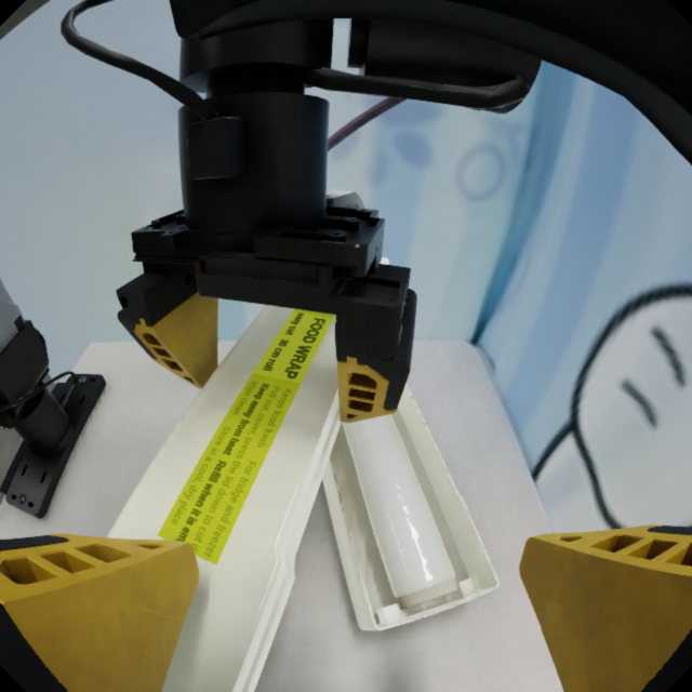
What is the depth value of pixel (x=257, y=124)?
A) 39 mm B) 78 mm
B
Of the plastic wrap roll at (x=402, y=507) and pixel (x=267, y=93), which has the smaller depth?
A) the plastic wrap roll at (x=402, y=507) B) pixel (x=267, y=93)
B
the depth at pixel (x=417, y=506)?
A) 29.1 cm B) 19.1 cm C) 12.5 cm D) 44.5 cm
B
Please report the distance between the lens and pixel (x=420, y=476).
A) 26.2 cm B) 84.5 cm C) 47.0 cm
A
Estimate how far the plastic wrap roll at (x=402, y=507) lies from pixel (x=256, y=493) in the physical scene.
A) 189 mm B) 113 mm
B
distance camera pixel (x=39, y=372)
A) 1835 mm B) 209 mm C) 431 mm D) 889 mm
B
